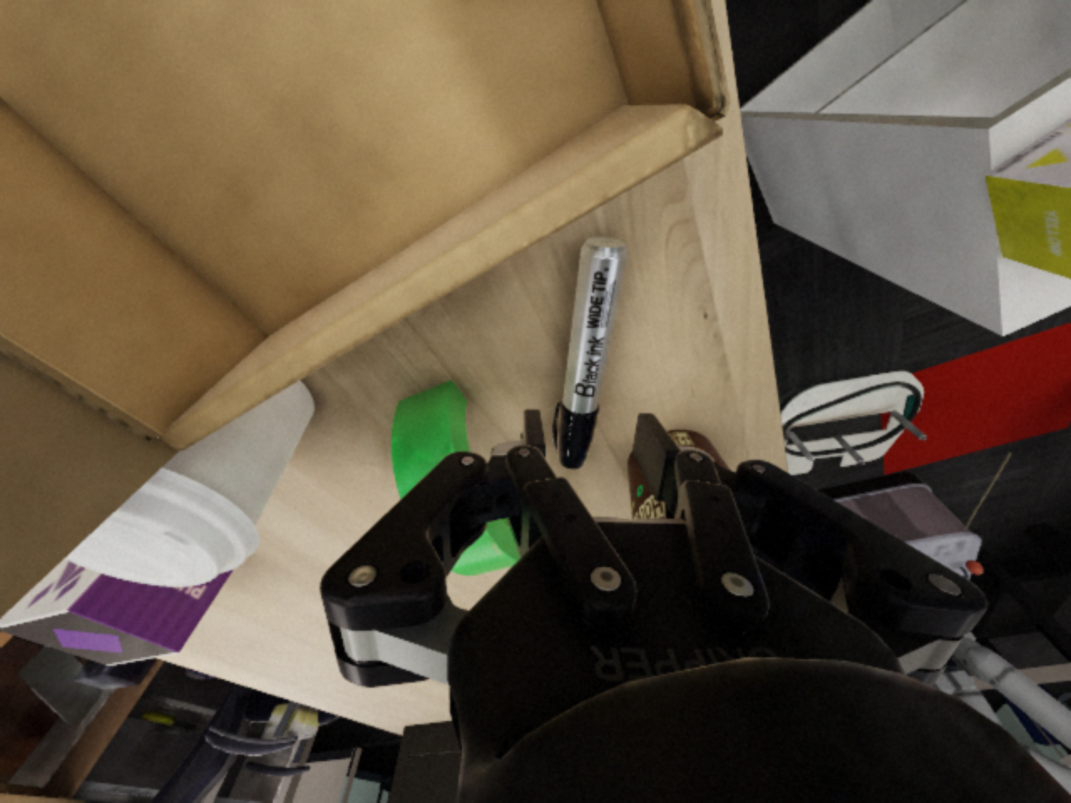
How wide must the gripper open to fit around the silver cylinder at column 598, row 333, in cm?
about 1.9 centimetres
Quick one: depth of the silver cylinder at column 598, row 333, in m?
about 0.181 metres
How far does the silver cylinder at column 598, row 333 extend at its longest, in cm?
about 9.0 centimetres
